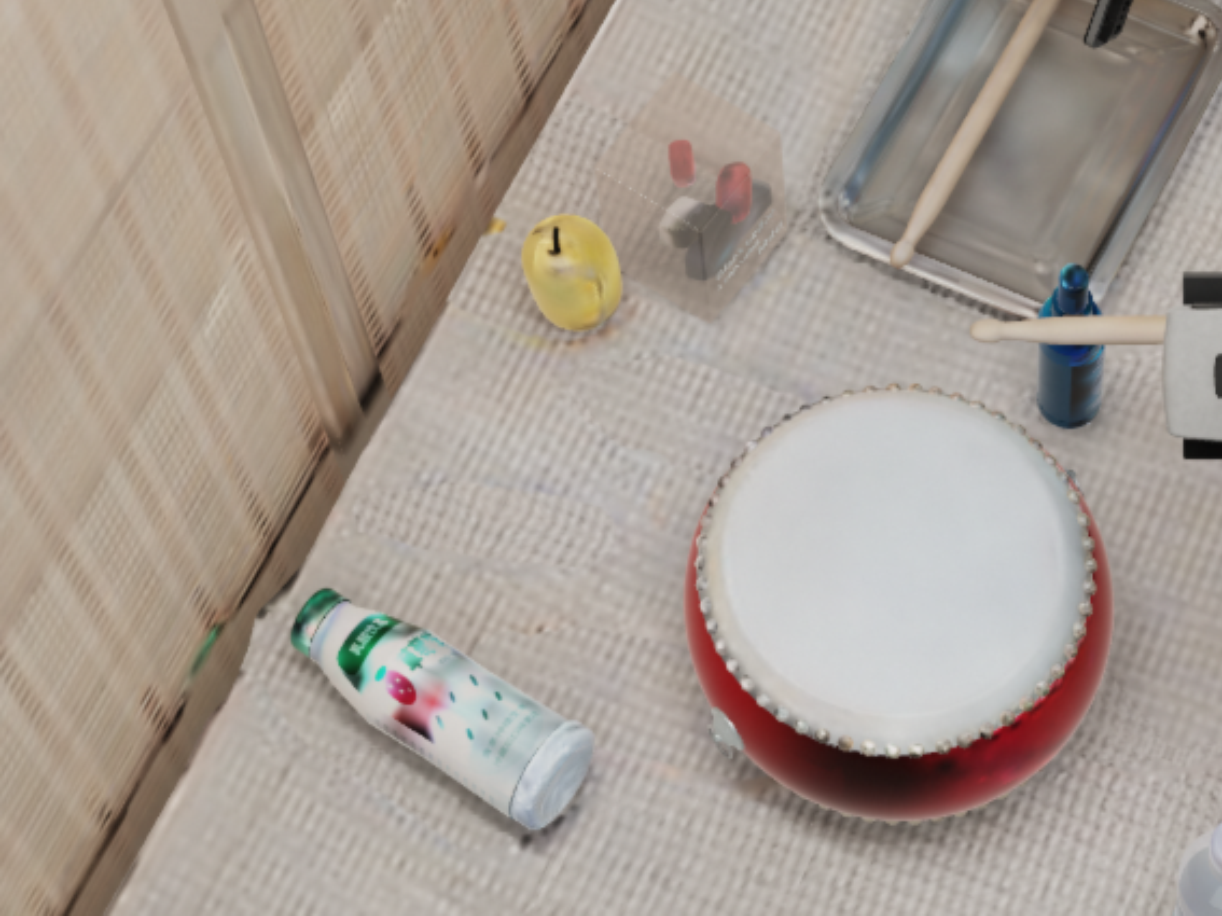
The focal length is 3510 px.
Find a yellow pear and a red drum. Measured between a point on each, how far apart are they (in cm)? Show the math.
Yellow pear: at (567, 272), depth ≈ 208.0 cm
Red drum: at (940, 686), depth ≈ 188.2 cm
Offset across the image ≈ 30.1 cm
Depth offset = 208.0 - 188.2 = 19.8 cm
Total distance = √(offset across the image² + depth offset²) = √(30.1² + 19.8²) = 36.0 cm
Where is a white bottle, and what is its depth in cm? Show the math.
Location: (376, 656)
Opposite edges: (316, 631), (577, 789)
Apparent size = √((577 - 316)² + (789 - 631)²) = 305 px
True size ≈ 17.4 cm
Distance = focal length × true size / apparent size = 3510 × 17.4 / 305 = 200.2 cm
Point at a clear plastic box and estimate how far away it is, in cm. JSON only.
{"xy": [703, 244], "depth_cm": 206.2}
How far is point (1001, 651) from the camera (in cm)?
189.1
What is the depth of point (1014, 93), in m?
2.216
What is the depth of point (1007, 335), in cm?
189.0
